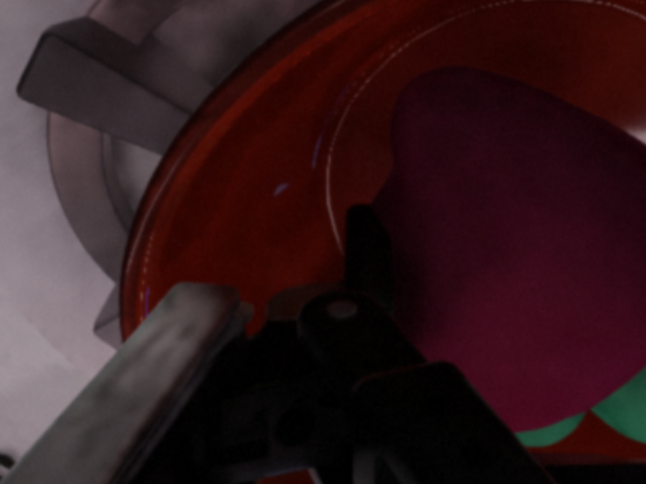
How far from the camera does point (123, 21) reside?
0.19 meters

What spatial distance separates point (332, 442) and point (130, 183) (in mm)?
122

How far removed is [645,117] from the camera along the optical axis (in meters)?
0.19

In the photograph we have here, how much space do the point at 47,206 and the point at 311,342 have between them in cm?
13.9

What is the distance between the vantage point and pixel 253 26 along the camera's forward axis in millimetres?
200

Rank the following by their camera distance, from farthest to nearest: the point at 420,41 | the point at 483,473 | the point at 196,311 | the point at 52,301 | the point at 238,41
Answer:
the point at 52,301
the point at 238,41
the point at 420,41
the point at 196,311
the point at 483,473

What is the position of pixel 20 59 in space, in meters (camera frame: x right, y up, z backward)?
(-0.070, 0.042, -0.211)

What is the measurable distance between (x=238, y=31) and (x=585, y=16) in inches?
2.83

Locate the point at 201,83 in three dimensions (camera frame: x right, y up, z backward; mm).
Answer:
(-27, 35, -204)

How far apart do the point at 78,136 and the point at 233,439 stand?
11.3 centimetres

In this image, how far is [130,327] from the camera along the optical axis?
158 mm

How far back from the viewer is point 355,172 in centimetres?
20.1

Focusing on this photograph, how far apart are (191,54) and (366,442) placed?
0.409 feet

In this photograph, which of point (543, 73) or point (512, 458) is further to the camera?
point (543, 73)

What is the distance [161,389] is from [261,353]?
0.03 metres

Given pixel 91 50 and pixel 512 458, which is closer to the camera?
pixel 512 458

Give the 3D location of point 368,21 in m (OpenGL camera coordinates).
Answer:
(0.008, 0.039, -0.165)

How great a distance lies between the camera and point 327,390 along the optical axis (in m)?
0.12

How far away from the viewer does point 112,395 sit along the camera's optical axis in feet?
0.33

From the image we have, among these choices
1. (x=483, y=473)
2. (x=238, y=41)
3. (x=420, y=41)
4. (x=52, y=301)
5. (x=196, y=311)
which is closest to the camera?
(x=483, y=473)

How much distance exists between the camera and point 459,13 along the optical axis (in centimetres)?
17.7

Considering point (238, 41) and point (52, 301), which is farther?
point (52, 301)

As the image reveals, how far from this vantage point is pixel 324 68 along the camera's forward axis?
0.17 m
